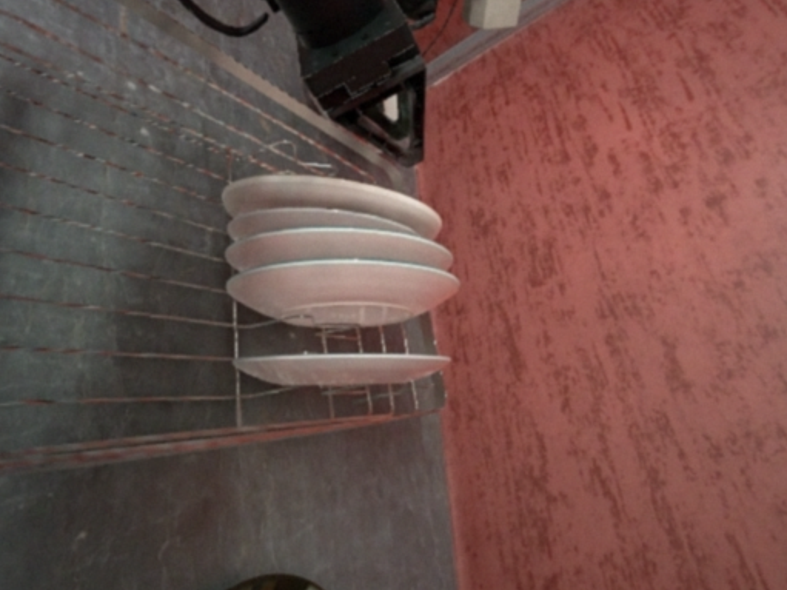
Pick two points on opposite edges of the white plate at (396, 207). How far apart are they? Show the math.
Physical size: about 17.8 cm
Edge pixels: (223, 191), (438, 214)
Size in pixels = sqrt((438 - 223)^2 + (214 - 191)^2) = 216 px
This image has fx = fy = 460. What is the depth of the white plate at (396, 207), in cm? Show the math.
Distance = focal length * physical size / size in pixels = 460 * 17.8 / 216 = 37.9 cm
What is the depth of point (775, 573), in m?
0.429
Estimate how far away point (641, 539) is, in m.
0.496
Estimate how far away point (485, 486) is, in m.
0.617
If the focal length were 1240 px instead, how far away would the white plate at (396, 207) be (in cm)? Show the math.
Distance = focal length * physical size / size in pixels = 1240 * 17.8 / 216 = 102.2 cm
